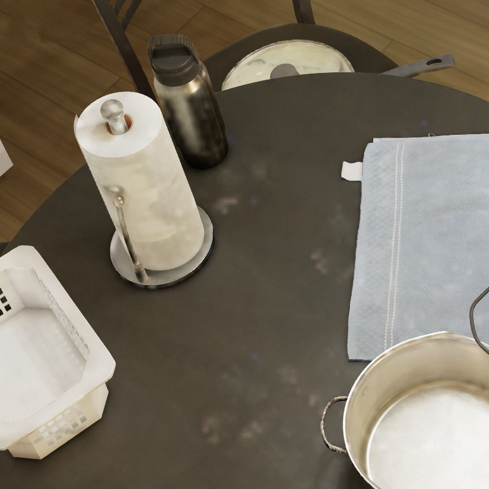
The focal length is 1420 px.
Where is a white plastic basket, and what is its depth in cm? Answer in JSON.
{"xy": [3, 365], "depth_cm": 216.1}
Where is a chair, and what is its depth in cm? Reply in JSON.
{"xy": [374, 64], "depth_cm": 282.5}
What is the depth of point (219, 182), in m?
2.333
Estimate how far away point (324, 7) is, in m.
3.640
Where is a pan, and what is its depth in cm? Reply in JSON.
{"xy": [403, 72], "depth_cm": 268.1}
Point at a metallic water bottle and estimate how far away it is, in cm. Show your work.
Position in the image: (187, 127)
Edge pixels: (169, 126), (219, 109)
Size in the image = sqrt((219 - 169)^2 + (126 - 109)^2) = 53 px
True size ≈ 8.6 cm
Distance = focal length * true size / size in the image = 1420 * 8.6 / 53 = 230.4 cm
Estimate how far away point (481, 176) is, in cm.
224.8
